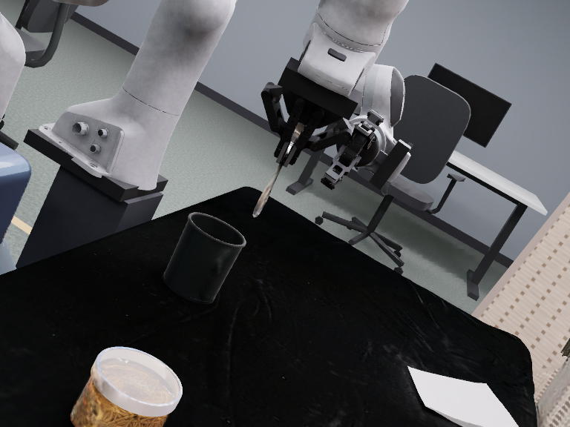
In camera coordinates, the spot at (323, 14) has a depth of 83.7 cm.
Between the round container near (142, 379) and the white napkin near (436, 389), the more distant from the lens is the white napkin.
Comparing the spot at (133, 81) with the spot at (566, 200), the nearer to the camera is the spot at (133, 81).
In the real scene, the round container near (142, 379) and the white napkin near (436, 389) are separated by 61.0 cm, point to point.
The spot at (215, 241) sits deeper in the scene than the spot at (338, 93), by 17.0 cm.
